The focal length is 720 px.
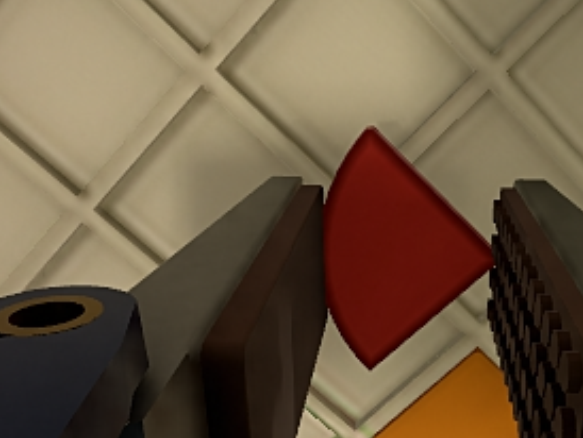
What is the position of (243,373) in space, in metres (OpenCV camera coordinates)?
(-0.003, 0.011, 0.051)

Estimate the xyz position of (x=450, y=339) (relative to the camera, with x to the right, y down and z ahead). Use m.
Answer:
(0.027, 0.020, 0.119)

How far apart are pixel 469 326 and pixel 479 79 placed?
0.039 metres

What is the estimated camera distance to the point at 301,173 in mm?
113

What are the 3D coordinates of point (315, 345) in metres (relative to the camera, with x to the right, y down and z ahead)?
(0.003, 0.016, 0.092)

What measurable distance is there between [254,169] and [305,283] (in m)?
0.038

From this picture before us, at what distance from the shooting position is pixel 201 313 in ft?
0.180

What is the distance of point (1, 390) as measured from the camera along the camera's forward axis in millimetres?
35

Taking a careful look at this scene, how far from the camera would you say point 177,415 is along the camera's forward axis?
46mm

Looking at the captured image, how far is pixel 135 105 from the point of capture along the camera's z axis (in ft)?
0.384

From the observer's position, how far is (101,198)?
11.9 centimetres

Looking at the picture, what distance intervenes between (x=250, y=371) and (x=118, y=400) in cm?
1.6

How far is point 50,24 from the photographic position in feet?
0.381

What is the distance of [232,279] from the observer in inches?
2.46

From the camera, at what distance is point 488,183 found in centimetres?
11.1
